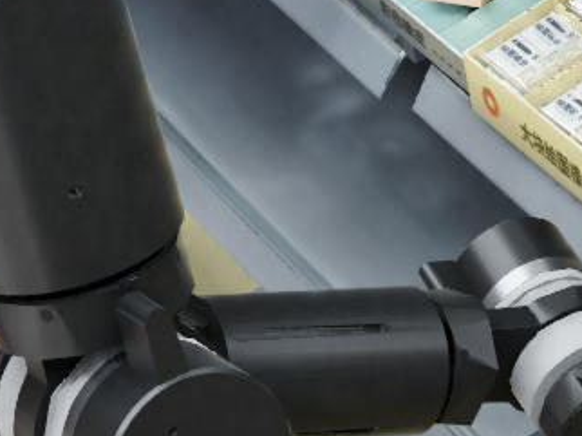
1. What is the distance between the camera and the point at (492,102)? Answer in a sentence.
Its depth is about 2.29 meters.
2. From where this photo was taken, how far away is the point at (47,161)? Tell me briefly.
Looks like 1.74 meters.
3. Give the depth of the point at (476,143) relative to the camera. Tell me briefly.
Looks like 2.33 meters.
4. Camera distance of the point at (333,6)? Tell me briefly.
Depth: 2.42 meters.
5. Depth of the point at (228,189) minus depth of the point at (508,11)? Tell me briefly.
Around 0.51 meters deeper.
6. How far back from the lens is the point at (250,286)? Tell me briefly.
3.56 meters from the camera.
